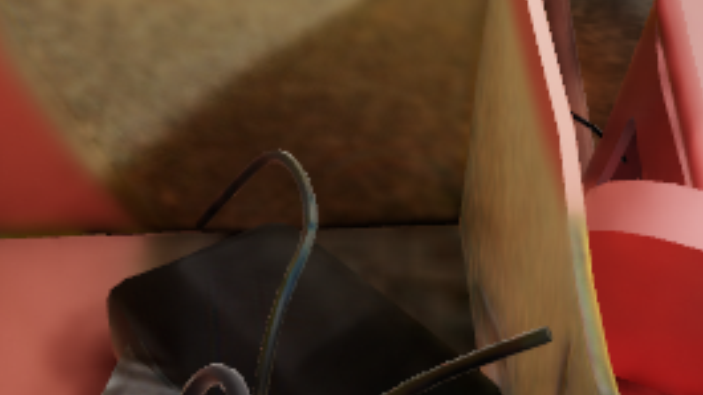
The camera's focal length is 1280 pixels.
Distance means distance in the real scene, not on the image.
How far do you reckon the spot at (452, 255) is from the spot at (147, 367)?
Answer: Roughly 14.8 cm in a straight line.
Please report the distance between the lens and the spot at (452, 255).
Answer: I'd say 55.2 cm.
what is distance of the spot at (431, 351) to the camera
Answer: Roughly 45.7 cm from the viewpoint.
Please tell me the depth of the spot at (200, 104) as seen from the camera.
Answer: Close to 51.3 cm.
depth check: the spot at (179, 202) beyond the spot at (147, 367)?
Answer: Yes
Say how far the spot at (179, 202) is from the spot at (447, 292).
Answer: roughly 12.2 cm
